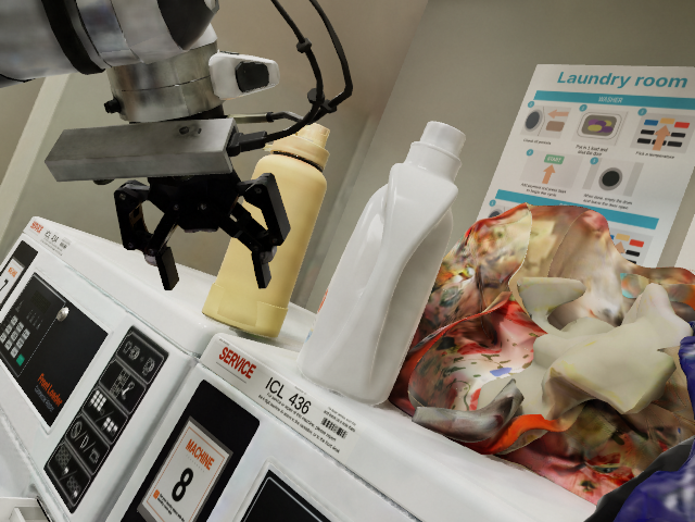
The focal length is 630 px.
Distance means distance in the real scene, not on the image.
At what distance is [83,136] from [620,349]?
473 mm

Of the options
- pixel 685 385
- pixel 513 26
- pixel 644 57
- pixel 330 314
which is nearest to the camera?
pixel 685 385

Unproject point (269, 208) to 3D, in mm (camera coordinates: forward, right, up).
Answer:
(531, -65, 44)

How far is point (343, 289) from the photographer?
2.048 ft

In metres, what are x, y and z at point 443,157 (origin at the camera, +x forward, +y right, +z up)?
(0.665, 0.101, 0.109)

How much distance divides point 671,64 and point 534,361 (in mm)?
873

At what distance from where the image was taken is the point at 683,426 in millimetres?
548

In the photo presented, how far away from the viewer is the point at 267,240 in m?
0.553

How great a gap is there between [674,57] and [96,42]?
1200 mm

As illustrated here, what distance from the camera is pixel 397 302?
0.620 metres

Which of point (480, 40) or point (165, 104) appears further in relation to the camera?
point (480, 40)

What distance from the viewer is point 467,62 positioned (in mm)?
1579

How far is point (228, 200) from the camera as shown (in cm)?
53.8

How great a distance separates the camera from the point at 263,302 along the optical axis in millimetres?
720

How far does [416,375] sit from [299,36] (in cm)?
53.3

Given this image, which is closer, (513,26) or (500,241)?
(500,241)

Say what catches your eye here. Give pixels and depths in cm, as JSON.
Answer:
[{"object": "white laundry detergent jug", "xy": [381, 325], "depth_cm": 59.0}, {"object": "beige cloth", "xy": [617, 374], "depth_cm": 55.5}]

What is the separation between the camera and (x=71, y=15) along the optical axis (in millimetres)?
356
